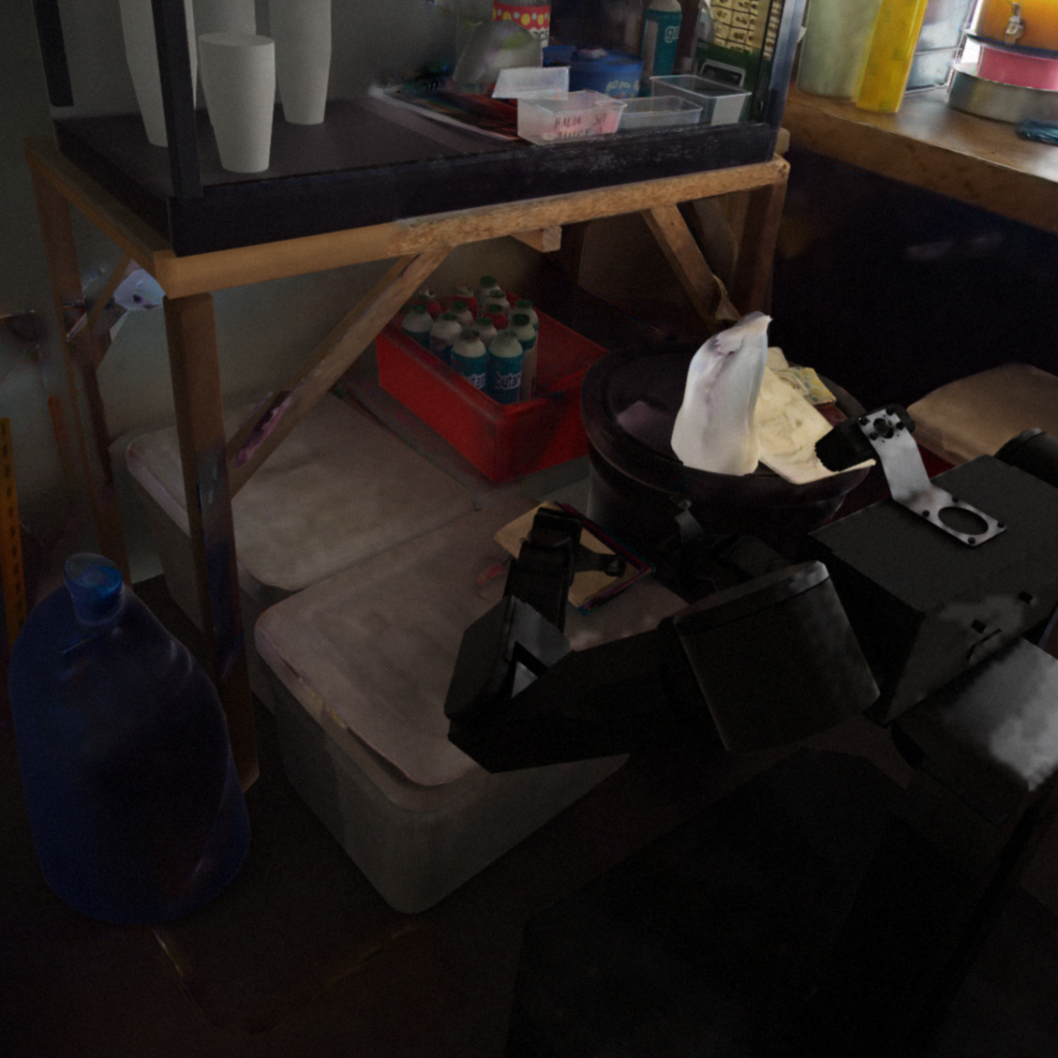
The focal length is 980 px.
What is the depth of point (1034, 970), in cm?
111.5
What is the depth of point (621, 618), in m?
1.441
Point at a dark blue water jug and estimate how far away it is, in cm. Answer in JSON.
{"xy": [89, 719], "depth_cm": 121.3}
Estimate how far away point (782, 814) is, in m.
1.269
